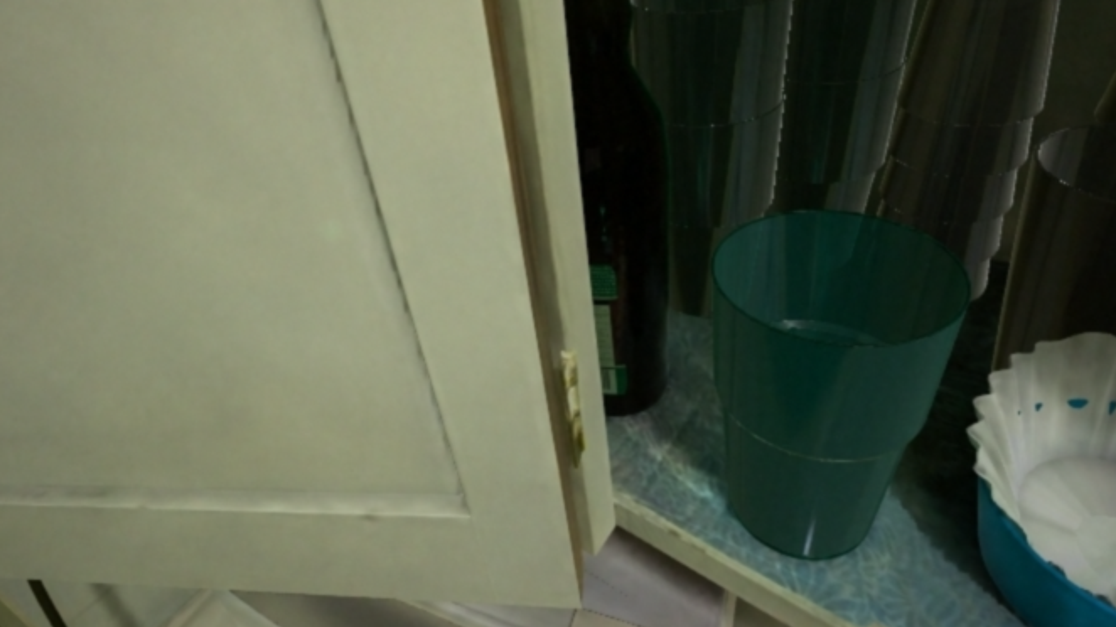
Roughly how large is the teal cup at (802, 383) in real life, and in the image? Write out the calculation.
True span ~ 15.4 cm
Opposite edges: (748, 532), (865, 214)
Span in pixels = sqrt((865 - 748)**2 + (532 - 214)**2) = 339 px
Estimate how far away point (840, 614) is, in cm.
28.4
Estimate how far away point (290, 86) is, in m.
0.200
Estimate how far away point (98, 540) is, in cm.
34.9
